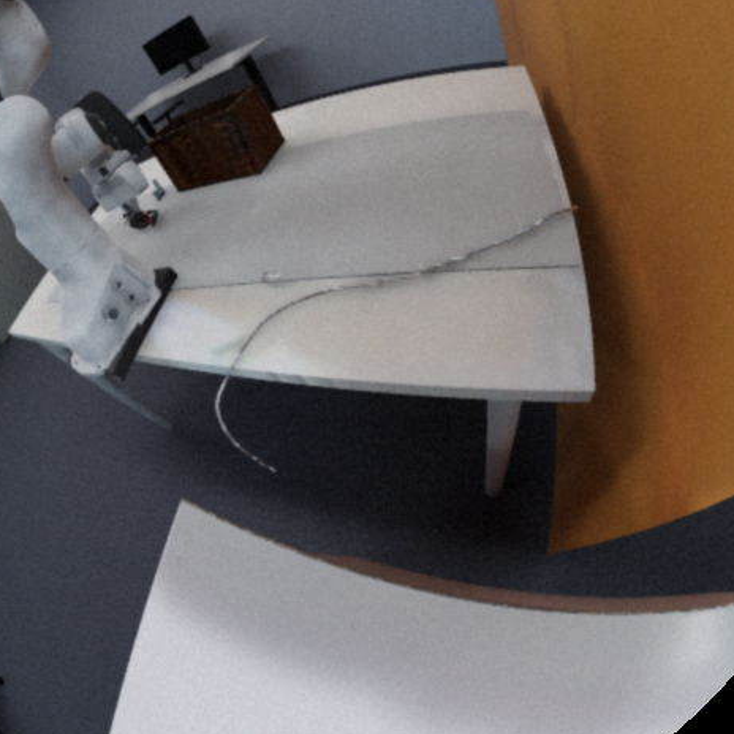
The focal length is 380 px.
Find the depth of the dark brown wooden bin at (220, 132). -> 58.5 cm
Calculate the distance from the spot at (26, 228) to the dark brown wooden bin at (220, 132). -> 41.3 cm
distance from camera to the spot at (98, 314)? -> 45.3 cm
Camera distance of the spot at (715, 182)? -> 16.4 cm
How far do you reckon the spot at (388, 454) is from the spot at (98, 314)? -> 84.5 cm
